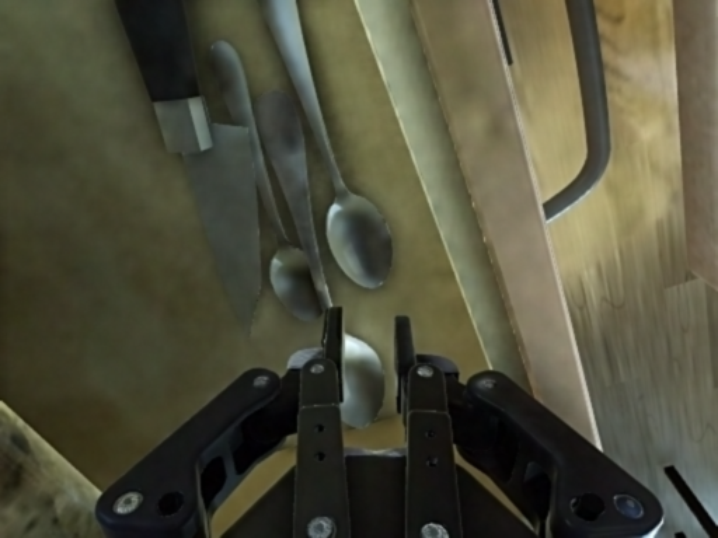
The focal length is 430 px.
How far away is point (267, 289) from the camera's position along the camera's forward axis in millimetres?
248

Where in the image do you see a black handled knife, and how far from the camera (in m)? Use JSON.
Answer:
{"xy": [227, 209], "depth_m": 0.219}

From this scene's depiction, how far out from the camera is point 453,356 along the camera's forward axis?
26.8 centimetres

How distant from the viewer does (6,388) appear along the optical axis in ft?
0.938

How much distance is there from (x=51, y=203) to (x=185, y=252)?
0.071 meters

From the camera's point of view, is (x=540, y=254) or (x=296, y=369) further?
(x=296, y=369)

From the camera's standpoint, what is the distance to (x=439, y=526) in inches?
3.56

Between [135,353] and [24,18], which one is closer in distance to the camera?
[24,18]

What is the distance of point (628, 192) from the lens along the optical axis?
0.996 m

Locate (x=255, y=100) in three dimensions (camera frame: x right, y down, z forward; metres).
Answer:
(-0.048, -0.078, 0.202)

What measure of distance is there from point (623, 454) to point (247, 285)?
1.591 metres

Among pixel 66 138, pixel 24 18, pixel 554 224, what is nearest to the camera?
pixel 24 18

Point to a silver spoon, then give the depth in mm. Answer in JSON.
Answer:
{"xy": [347, 220], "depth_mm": 225}

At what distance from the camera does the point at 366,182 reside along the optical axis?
0.219 meters

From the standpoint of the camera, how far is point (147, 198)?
22.4 cm

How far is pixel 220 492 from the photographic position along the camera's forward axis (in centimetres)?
12.9

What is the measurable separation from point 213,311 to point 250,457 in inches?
5.07

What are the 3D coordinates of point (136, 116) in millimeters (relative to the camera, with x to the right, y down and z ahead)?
(-105, -72, 206)

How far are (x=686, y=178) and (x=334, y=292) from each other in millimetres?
168

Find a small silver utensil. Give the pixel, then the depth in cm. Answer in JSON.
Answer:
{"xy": [290, 287], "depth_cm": 24.4}
